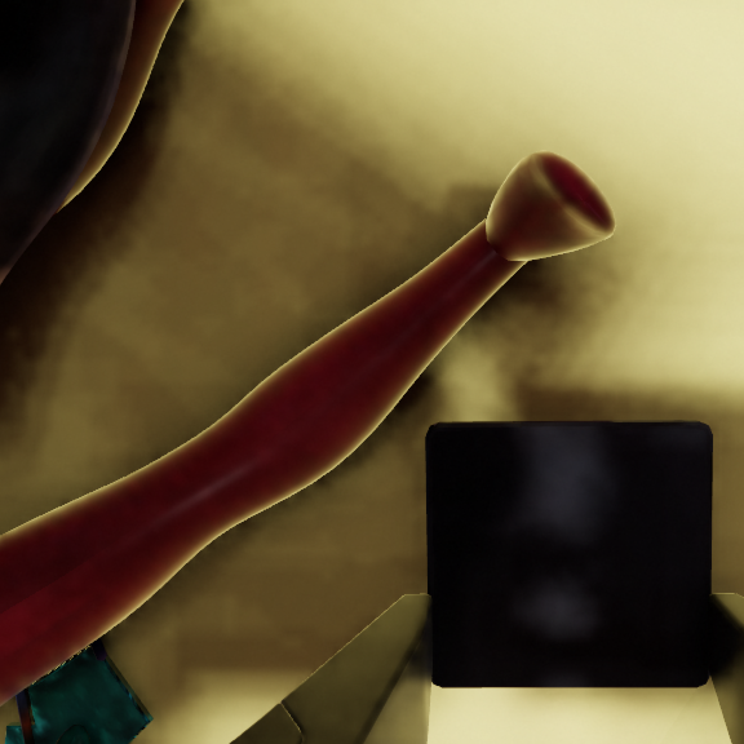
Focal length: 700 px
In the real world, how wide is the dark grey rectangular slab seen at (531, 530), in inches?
1.6
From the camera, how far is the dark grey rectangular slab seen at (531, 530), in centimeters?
10.3
